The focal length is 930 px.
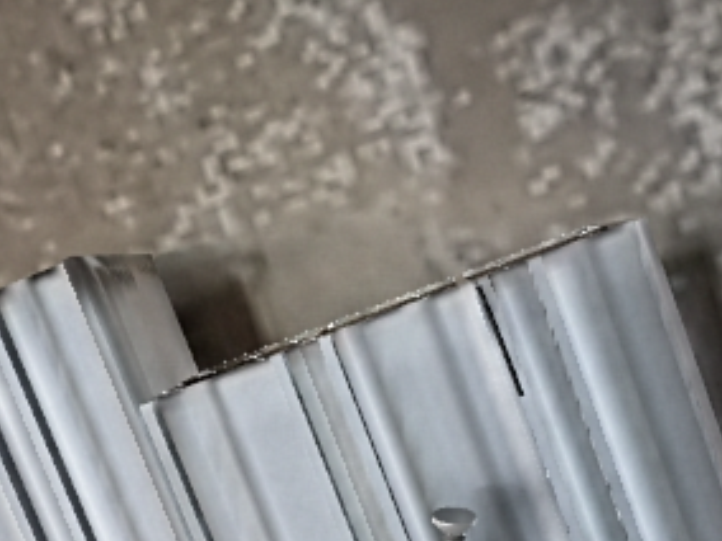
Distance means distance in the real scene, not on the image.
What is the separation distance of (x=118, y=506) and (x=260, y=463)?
28mm

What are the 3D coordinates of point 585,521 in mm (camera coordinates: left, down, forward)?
(-39, 44, 157)

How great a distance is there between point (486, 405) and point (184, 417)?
0.175ft

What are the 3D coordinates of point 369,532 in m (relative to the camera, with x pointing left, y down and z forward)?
(-0.002, 0.047, 0.160)

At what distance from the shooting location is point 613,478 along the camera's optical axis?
0.499ft

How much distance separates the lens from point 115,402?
0.16m

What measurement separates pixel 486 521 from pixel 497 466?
1.0 centimetres

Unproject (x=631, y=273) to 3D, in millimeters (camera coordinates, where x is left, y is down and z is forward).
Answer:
(-45, 1, 155)

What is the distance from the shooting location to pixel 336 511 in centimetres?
15.6

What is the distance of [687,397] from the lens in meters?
0.15

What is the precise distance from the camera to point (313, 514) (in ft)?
0.53

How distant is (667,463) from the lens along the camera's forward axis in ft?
0.51

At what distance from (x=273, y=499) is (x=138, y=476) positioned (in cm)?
2.5

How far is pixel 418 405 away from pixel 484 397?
0.01 meters

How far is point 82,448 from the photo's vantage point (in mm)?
164

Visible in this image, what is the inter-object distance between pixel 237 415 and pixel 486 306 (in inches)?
1.87

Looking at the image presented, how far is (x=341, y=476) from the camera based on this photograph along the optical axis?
16.0 cm

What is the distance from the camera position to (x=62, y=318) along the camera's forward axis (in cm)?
16.3
